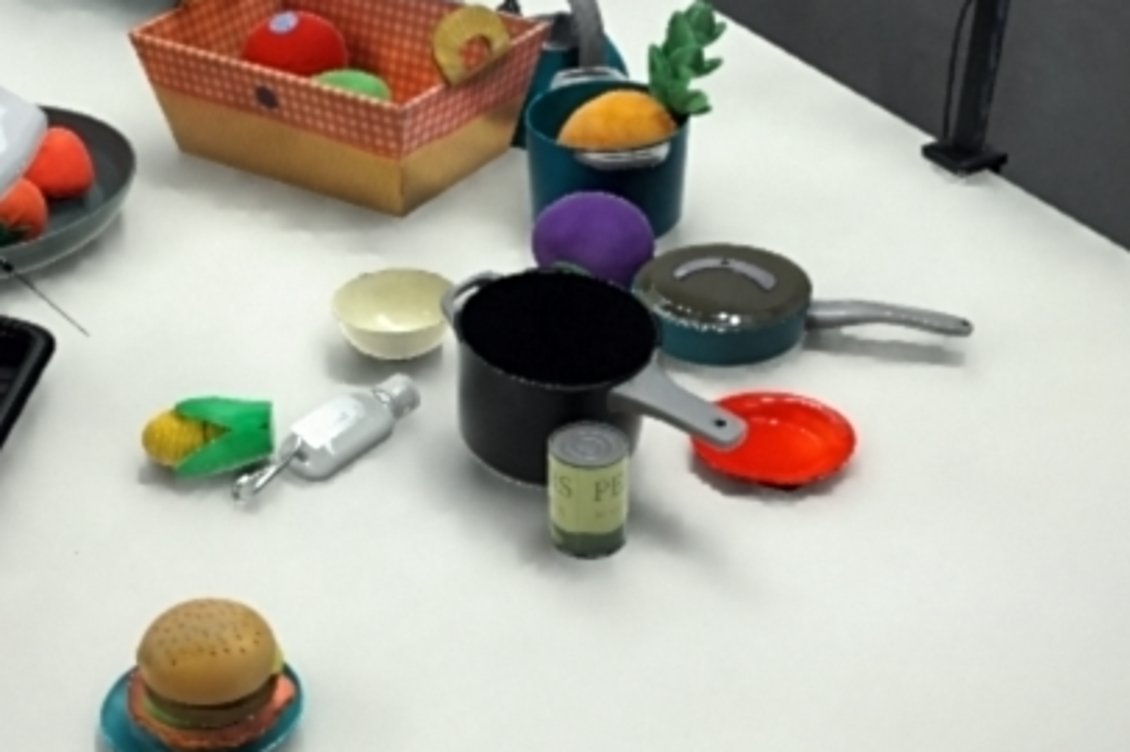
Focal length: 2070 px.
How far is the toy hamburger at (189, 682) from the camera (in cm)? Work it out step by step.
Actual size ≈ 8.0 cm
Opposite edges: (128, 709), (277, 644)
Size in the image = √((277 − 128)² + (709 − 644)²) = 163 px
Depth = focal length × actual size ÷ size in the image = 2070 × 8.0 ÷ 163 = 101.6 cm
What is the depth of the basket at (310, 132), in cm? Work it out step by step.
Actual size ≈ 29.4 cm
Opposite edges: (128, 33), (514, 129)
Size in the image = √((514 − 128)² + (129 − 33)²) = 398 px
Depth = focal length × actual size ÷ size in the image = 2070 × 29.4 ÷ 398 = 152.9 cm
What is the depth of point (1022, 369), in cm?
127.0
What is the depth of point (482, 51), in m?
1.550
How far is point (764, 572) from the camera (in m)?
1.109
